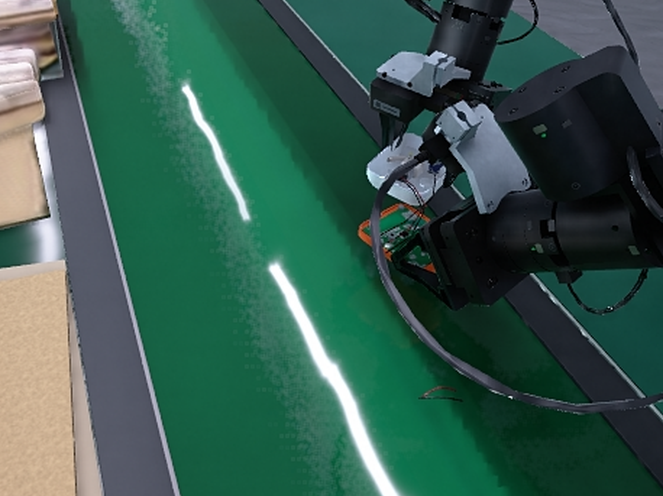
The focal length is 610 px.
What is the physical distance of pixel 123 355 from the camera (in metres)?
0.476

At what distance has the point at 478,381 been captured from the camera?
314 millimetres

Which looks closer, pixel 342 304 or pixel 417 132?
pixel 342 304

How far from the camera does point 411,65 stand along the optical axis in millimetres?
501

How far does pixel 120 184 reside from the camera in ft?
2.062

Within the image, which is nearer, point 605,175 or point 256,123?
point 605,175

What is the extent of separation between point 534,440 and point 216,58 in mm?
642

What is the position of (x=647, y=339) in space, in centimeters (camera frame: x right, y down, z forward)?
(26.5, 7.6, 52.4)

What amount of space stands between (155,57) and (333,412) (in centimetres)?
59.6

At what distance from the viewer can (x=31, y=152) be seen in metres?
0.653

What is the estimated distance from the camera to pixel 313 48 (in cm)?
87.2

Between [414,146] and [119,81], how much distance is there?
0.413 m

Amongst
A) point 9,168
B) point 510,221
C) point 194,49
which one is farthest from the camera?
point 194,49

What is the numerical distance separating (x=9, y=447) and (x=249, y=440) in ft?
0.540

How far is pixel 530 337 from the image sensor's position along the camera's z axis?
0.523m

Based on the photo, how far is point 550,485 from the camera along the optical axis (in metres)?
0.431

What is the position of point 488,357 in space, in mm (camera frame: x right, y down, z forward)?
(128, 90, 505)
